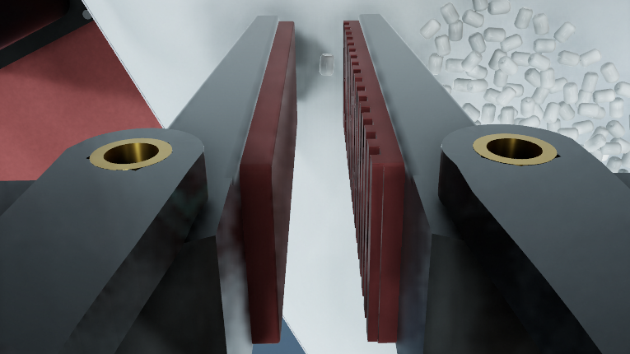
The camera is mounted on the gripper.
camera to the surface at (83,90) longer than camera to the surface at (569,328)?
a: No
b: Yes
b: Yes
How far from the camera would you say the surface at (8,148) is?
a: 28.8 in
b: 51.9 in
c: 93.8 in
a: 28.8 in
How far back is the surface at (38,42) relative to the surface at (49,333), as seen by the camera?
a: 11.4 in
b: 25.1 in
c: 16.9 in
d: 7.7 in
b: 25.1 in
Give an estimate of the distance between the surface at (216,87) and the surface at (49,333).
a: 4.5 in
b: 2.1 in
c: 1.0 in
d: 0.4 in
b: 2.1 in
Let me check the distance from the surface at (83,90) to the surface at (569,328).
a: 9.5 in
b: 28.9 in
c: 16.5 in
b: 28.9 in
